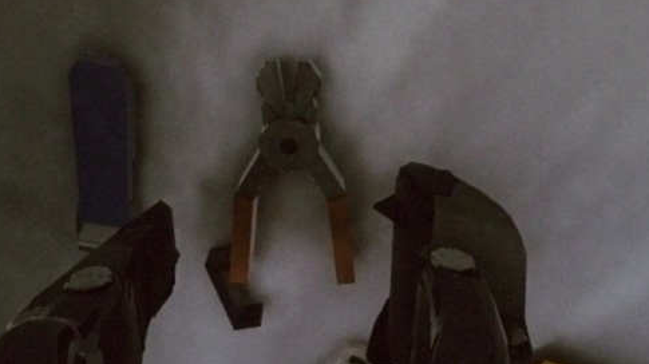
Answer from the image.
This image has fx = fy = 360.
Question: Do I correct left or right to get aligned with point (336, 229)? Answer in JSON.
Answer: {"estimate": "right"}

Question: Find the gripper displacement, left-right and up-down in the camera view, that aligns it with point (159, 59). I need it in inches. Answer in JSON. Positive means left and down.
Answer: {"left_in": 1.6, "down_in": -2.2}

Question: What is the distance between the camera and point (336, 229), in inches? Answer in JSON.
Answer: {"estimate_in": 5.1}

